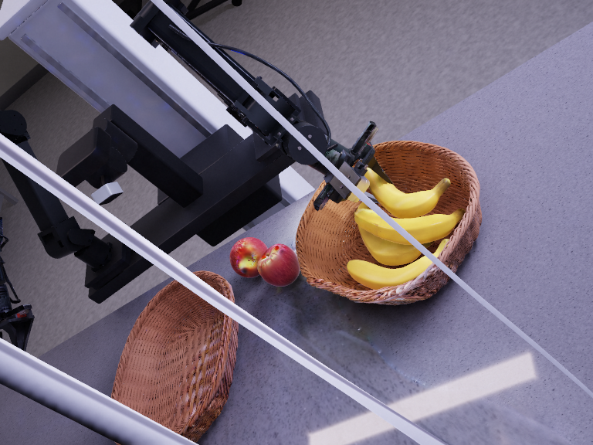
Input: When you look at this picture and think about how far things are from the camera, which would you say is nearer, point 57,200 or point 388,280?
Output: point 388,280
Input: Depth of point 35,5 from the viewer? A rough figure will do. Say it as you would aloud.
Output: one hundred sixty-four centimetres
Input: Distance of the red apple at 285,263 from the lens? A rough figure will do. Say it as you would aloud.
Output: one hundred forty-seven centimetres
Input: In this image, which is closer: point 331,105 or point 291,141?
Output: point 291,141
